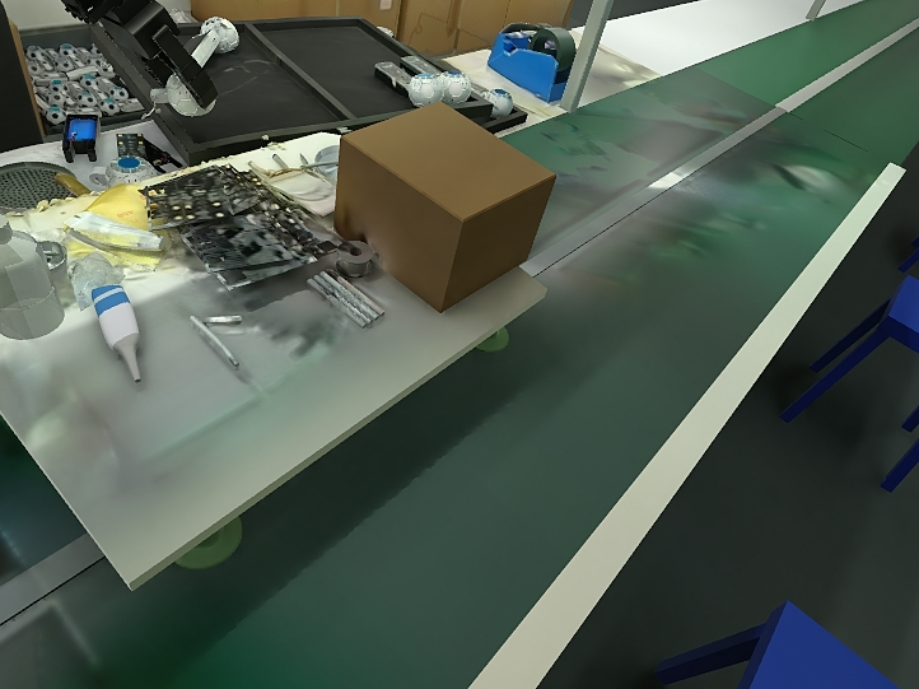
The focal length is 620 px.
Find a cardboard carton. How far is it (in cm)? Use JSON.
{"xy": [474, 200], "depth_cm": 69.0}
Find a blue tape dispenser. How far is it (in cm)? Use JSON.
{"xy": [531, 75], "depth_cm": 148.3}
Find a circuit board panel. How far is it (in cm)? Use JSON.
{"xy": [191, 209], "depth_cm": 73.7}
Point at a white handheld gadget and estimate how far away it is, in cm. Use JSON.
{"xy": [395, 77], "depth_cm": 117.3}
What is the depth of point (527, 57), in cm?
147.3
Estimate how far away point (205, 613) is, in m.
0.55
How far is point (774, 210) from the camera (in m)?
1.35
